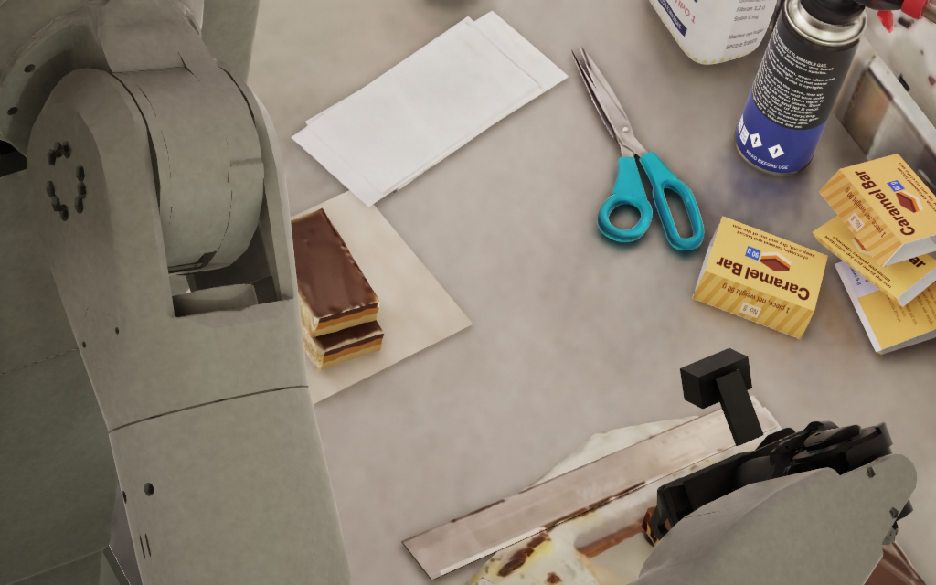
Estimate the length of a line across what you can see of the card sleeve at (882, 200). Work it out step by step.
True size ~ 9.5 cm
Endpoints: (853, 165), (926, 253)
Size in the image = sqrt((926 - 853)**2 + (253 - 165)**2) = 114 px
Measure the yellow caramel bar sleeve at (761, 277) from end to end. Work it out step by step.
True size ~ 9.5 cm
Endpoints: (705, 256), (816, 298)
Size in the image = sqrt((816 - 705)**2 + (298 - 256)**2) = 119 px
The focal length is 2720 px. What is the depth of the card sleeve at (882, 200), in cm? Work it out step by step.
Depth = focal length * true size / size in the image = 2720 * 9.5 / 114 = 226.7 cm
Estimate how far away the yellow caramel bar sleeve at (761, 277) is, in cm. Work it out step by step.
Depth = focal length * true size / size in the image = 2720 * 9.5 / 119 = 217.1 cm
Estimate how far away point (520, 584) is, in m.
1.997
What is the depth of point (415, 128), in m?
2.243
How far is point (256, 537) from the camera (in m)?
1.451
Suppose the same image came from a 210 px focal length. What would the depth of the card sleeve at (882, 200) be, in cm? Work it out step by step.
Depth = focal length * true size / size in the image = 210 * 9.5 / 114 = 17.5 cm
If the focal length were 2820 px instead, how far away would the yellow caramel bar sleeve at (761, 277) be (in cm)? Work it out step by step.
Depth = focal length * true size / size in the image = 2820 * 9.5 / 119 = 225.1 cm
